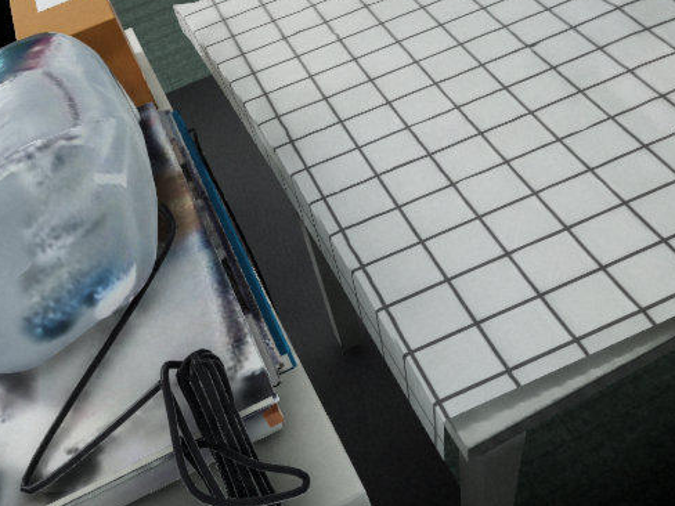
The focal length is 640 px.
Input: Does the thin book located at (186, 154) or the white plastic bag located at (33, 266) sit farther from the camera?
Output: the thin book
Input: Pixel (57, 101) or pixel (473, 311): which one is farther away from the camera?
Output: pixel (473, 311)
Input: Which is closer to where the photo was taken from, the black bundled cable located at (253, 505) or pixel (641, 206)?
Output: the black bundled cable located at (253, 505)
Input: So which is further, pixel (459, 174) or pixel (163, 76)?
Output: pixel (163, 76)
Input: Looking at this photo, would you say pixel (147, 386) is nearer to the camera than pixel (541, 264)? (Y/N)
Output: Y
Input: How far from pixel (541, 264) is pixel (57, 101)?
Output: 334 mm
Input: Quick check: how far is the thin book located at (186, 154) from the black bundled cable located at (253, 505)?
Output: 278 mm
